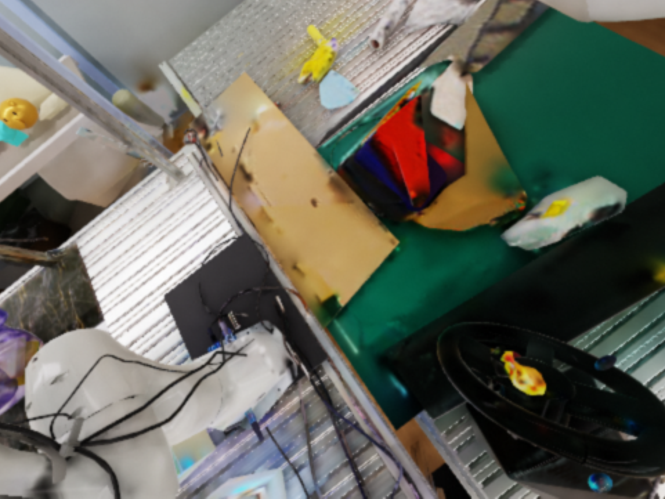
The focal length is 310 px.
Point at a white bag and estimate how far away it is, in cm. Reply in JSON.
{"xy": [604, 195], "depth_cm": 62.1}
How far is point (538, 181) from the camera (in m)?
0.698
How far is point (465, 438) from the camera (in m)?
0.587
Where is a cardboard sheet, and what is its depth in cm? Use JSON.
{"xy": [288, 180], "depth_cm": 85.3}
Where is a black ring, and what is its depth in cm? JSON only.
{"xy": [578, 449], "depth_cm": 34.1}
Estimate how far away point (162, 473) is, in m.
0.336
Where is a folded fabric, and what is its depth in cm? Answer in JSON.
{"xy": [361, 179], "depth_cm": 80.4}
